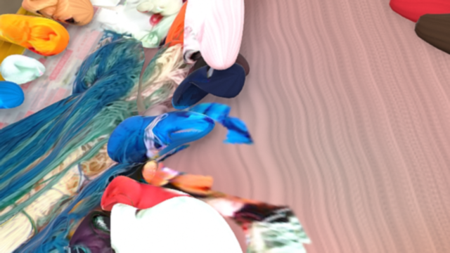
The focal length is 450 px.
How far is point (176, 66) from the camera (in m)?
0.787
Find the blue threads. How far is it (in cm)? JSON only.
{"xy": [110, 95], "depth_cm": 76.4}
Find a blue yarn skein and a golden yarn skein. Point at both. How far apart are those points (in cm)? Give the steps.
Blue yarn skein: at (136, 142), depth ≈ 62.1 cm
Golden yarn skein: at (25, 29), depth ≈ 89.7 cm
Difference across the image ≈ 34.6 cm
Depth difference = 89.7 - 62.1 = 27.6 cm
Total distance = √(difference across the image² + depth difference²) = √(34.6² + 27.6²) = 44.3 cm
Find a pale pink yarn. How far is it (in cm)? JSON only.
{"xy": [204, 25], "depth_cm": 66.4}
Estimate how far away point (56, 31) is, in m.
0.916
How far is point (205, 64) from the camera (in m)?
0.715
